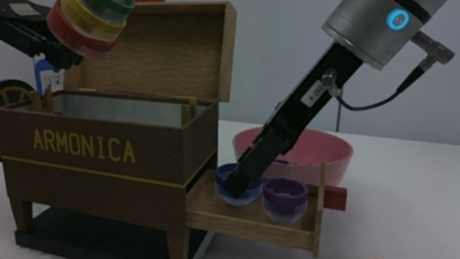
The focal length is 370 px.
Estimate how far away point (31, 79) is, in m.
1.061
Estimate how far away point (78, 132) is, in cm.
33.2
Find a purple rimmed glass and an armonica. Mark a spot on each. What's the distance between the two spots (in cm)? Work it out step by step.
Purple rimmed glass: pixel (285, 198), depth ≈ 30.5 cm
Armonica: pixel (162, 118), depth ≈ 40.9 cm
Gap in the image plane ≈ 12.7 cm
Depth gap = 40.9 − 30.5 = 10.4 cm
Total distance = √(gap in the image plane² + depth gap²) = √(12.7² + 10.4²) = 16.4 cm
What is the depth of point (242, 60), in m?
0.832
